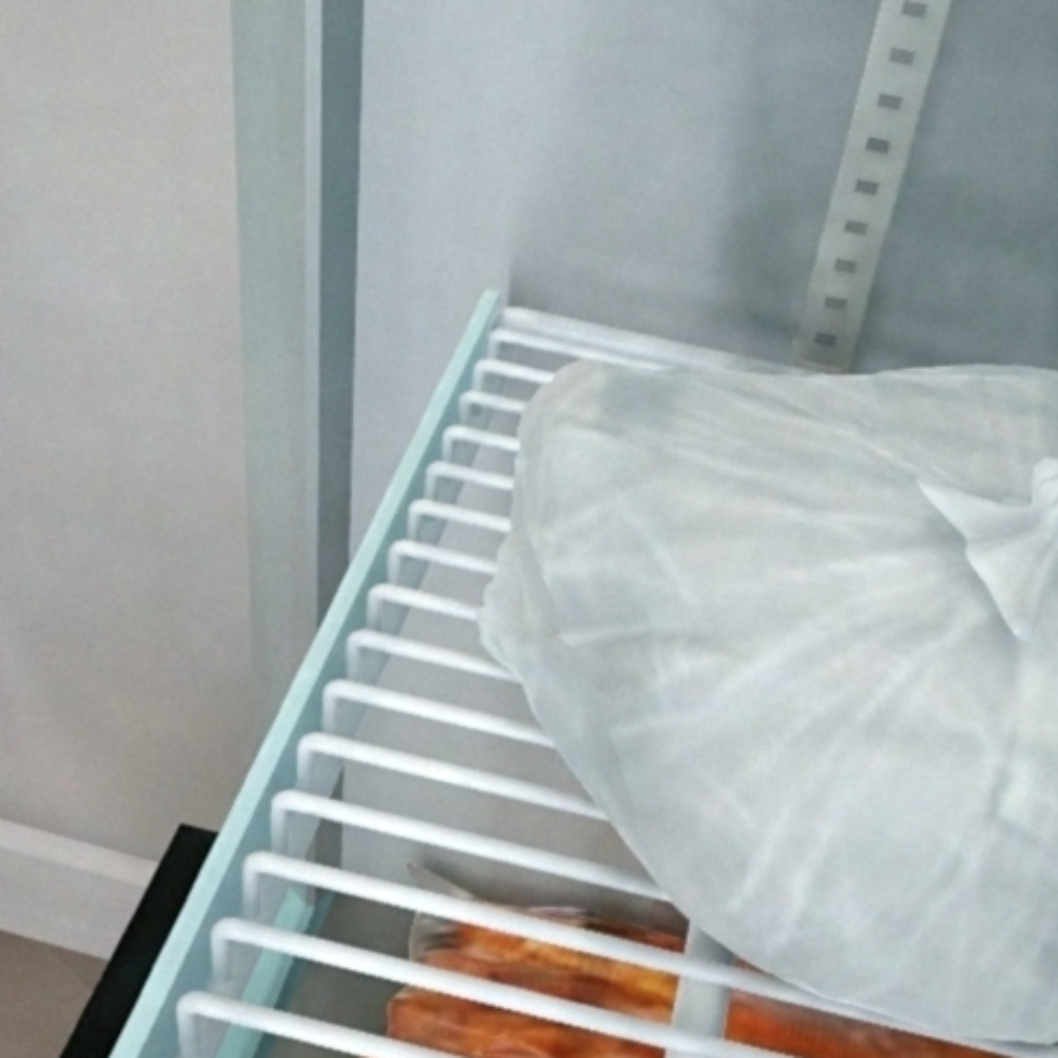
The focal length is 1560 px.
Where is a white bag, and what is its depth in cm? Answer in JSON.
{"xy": [959, 727], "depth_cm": 26.1}
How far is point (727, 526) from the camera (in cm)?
28.7
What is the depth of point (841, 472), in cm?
29.1
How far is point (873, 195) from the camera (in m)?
0.431
